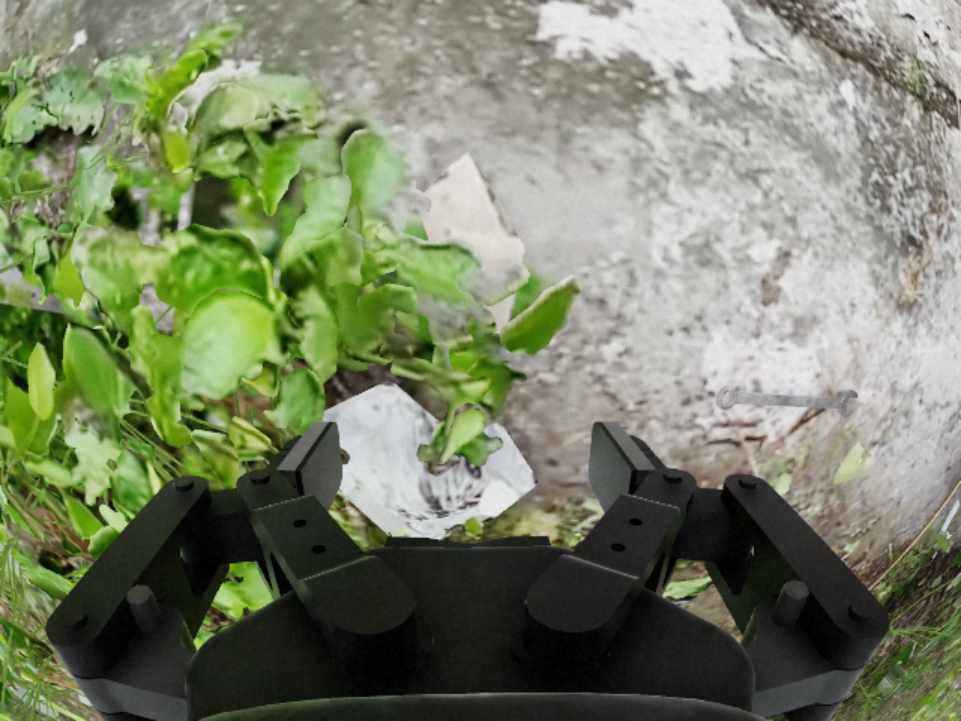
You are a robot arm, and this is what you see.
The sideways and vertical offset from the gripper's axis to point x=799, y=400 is 0.24 meters right and 0.04 meters down.
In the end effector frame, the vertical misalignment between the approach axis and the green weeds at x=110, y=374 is 0.02 meters up.
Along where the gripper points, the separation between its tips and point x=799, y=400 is 0.13 meters.
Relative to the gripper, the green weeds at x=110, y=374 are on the left.
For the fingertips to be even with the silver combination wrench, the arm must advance 0.13 meters.
